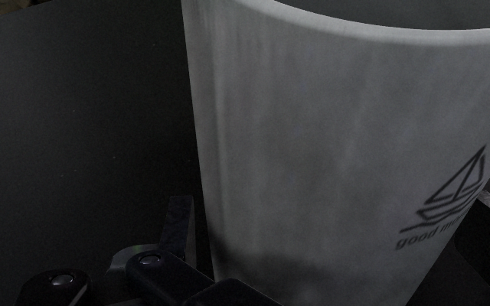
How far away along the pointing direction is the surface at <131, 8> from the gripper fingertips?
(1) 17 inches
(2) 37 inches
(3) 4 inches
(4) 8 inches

4

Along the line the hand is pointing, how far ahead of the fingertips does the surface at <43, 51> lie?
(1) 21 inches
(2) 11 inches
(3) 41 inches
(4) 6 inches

4

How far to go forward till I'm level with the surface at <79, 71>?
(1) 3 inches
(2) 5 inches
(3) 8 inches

2

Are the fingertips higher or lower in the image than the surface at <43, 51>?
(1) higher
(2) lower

2

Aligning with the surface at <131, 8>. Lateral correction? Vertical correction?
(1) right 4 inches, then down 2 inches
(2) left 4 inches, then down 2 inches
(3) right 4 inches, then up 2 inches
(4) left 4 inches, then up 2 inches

4

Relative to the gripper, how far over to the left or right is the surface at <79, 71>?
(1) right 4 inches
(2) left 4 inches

2

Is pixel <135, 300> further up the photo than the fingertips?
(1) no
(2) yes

1

